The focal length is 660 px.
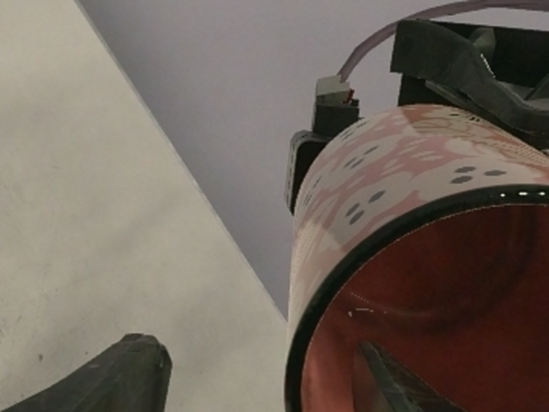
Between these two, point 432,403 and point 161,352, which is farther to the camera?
point 161,352

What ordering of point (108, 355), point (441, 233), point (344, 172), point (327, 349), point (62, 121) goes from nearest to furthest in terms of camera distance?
point (108, 355)
point (344, 172)
point (327, 349)
point (441, 233)
point (62, 121)

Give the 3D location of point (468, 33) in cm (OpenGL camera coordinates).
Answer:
(7.7, 6.9, -26.9)

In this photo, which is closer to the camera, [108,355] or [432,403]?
[432,403]

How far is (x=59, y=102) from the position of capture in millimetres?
619

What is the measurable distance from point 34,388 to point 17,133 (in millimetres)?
220

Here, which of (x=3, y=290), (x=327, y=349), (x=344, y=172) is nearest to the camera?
(x=344, y=172)

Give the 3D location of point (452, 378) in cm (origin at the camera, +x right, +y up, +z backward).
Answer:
(5.7, -5.6, -21.2)

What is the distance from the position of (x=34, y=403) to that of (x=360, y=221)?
0.231 feet

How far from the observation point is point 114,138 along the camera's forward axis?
0.664m

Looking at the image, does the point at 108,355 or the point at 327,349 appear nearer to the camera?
the point at 108,355

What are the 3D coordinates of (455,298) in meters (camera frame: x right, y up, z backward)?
(0.067, -0.034, -0.244)

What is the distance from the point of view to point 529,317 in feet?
0.703

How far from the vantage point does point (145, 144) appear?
0.703 m

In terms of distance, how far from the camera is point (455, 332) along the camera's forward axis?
0.778ft

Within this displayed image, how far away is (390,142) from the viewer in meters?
0.177

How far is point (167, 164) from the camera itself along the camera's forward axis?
71.8cm

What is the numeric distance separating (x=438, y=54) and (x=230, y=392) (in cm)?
44.8

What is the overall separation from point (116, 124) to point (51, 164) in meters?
0.119

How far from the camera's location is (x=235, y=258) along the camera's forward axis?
74.2 centimetres

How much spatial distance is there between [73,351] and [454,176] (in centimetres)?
42.7

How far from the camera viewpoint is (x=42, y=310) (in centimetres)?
49.1

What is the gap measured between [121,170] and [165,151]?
0.292 feet
